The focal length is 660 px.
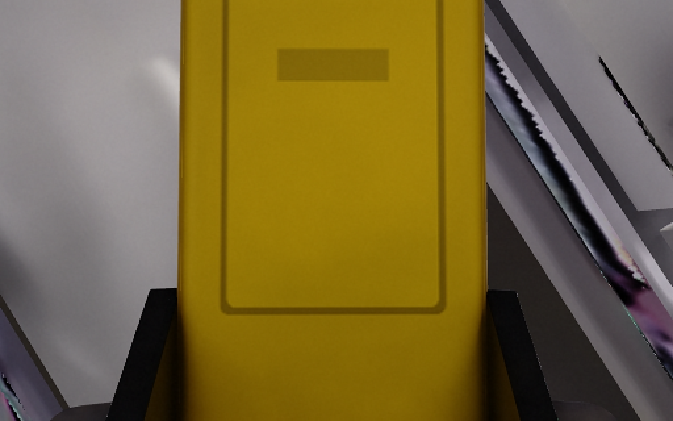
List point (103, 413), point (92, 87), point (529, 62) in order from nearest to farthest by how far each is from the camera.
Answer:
point (103, 413) → point (92, 87) → point (529, 62)

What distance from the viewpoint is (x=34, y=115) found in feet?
0.679

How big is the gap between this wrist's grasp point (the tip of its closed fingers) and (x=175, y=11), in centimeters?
11.1

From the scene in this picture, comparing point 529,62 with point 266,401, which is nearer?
point 266,401

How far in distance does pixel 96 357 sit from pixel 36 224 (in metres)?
0.045

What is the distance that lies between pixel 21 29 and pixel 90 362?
0.107 m

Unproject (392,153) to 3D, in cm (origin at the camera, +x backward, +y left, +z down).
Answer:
(-14.2, -1.2, -1.2)

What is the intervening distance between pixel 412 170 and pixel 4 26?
0.147 meters

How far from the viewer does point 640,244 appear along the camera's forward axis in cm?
26.7

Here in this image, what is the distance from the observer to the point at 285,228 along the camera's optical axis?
0.461 ft

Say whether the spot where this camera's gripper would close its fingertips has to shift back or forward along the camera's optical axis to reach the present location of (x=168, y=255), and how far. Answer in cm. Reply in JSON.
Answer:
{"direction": "forward", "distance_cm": 4.9}

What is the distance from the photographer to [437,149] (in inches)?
5.58

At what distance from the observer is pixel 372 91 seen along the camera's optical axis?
0.142 metres

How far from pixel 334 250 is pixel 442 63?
0.153 ft

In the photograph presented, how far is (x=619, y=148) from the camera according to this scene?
23.0cm

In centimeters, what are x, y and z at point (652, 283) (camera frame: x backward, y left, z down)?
(-27.9, -13.4, 3.1)

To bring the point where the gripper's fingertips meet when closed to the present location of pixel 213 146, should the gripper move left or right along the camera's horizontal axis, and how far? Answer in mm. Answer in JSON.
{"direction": "left", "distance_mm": 26}

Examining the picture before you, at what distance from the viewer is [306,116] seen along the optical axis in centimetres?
14.2

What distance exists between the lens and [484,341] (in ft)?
0.463

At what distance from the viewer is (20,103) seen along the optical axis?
20.7cm

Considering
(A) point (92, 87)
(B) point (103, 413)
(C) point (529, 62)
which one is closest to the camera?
(B) point (103, 413)

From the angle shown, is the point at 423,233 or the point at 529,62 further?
the point at 529,62

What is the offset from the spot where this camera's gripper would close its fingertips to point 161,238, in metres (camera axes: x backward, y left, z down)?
(-0.049, 0.054, -0.012)

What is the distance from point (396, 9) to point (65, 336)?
0.141 meters

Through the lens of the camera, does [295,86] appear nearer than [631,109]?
Yes

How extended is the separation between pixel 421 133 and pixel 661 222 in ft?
0.549

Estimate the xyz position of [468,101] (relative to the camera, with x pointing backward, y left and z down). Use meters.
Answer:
(-0.142, -0.029, -0.023)
